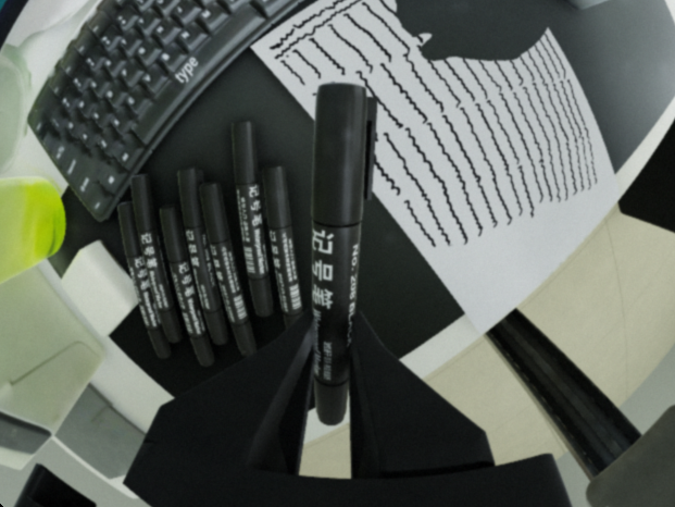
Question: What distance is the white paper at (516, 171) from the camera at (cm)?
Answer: 20.2 centimeters

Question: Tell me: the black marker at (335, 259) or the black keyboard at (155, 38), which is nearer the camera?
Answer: the black marker

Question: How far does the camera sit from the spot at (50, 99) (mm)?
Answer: 144 millimeters

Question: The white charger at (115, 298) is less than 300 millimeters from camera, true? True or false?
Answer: true

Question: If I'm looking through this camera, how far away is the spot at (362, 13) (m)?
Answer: 0.158 meters

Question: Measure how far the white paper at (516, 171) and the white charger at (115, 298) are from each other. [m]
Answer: 0.329 meters

